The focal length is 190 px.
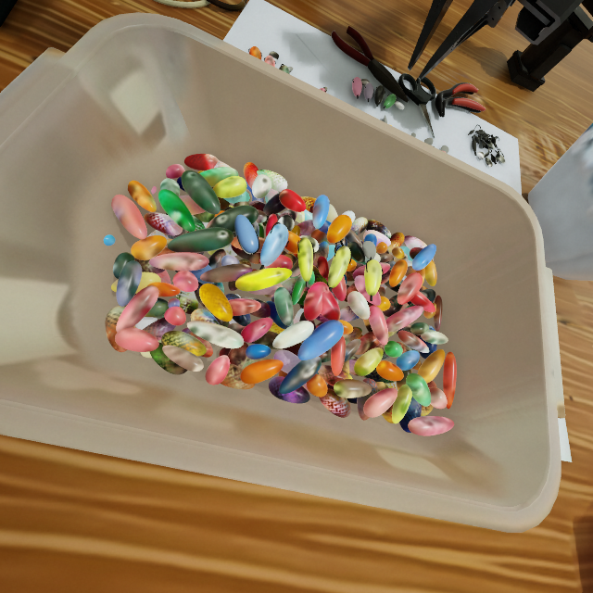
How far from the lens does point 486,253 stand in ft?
0.536

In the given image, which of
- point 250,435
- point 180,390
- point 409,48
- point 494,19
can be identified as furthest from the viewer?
point 409,48

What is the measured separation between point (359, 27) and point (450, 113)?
0.206 m

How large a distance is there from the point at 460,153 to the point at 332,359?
15.02 inches

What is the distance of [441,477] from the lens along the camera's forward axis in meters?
0.102

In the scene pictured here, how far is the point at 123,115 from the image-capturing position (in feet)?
0.383

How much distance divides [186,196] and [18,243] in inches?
3.44

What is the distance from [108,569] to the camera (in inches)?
4.71

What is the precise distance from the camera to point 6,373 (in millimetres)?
77

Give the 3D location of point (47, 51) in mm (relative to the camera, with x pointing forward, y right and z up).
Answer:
(93, -121, 119)

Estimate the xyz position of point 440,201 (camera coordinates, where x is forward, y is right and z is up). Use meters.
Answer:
(0.164, 0.123, 0.081)

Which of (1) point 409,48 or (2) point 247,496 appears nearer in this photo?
(2) point 247,496

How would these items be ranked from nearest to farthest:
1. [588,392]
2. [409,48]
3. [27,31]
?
[27,31] → [588,392] → [409,48]

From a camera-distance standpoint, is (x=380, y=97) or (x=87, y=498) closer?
(x=87, y=498)

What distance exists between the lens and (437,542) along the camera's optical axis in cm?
16.4

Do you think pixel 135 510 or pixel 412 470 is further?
pixel 135 510

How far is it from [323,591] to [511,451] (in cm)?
16.6

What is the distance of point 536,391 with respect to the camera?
114mm

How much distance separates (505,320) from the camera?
0.452ft

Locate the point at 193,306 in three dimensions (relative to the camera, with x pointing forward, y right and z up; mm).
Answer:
(150, -81, -8)

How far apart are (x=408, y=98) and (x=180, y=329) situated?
447 millimetres

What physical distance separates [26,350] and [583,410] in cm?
50.9

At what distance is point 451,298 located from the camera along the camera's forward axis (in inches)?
6.92
